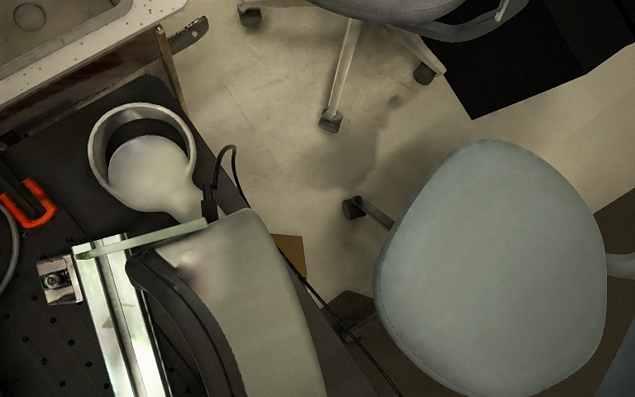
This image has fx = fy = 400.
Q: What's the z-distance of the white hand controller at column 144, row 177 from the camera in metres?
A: 0.350 metres.
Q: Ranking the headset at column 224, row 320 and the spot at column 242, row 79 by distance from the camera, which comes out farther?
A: The spot at column 242, row 79.
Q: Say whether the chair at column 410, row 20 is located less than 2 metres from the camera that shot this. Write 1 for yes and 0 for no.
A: 1
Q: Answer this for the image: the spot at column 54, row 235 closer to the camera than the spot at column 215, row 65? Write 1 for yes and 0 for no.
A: 1
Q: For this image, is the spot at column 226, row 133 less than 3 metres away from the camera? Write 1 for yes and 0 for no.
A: 1
